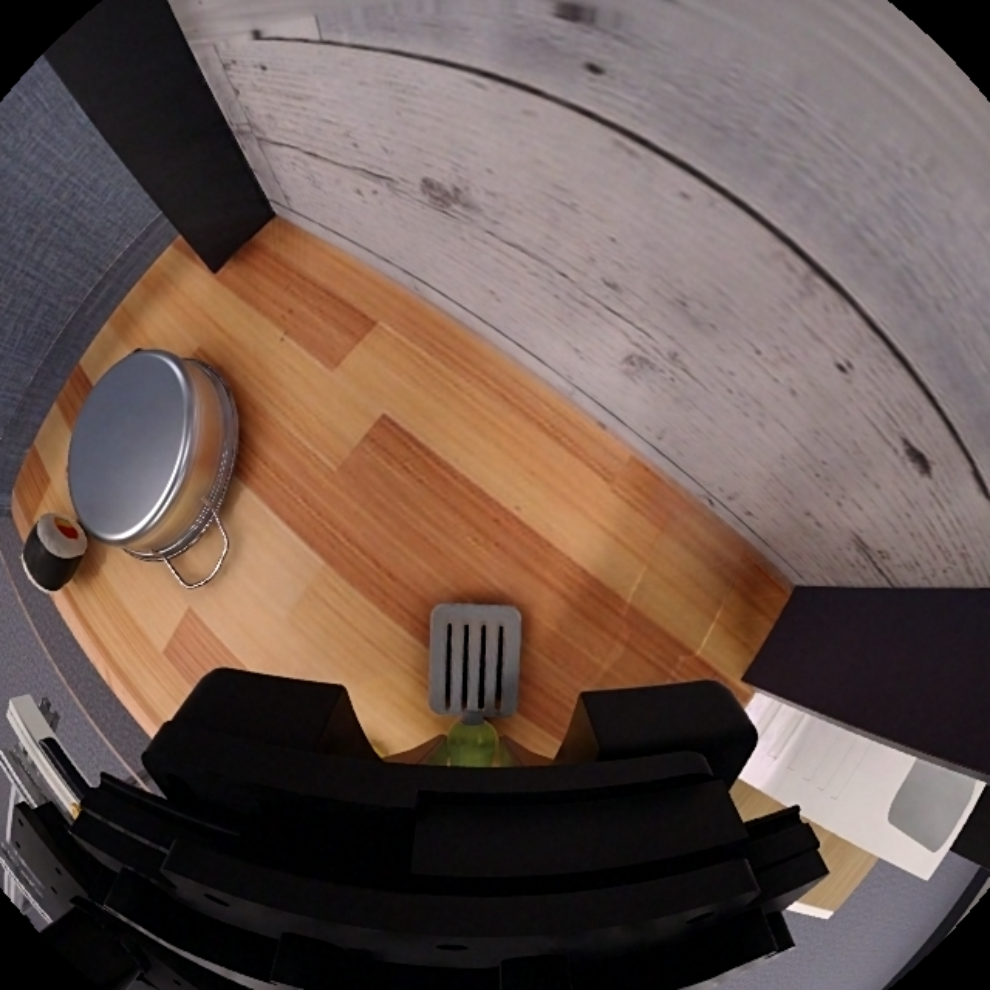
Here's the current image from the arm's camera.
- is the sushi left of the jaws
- yes
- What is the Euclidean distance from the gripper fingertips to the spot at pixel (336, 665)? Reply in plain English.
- 2.4 inches from the fingertips.
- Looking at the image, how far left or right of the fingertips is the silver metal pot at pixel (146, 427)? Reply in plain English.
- It comes to 5.2 inches left.
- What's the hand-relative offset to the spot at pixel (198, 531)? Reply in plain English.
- About 4.6 inches left, 2.6 inches up and 1.6 inches forward.
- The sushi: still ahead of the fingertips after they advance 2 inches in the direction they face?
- no
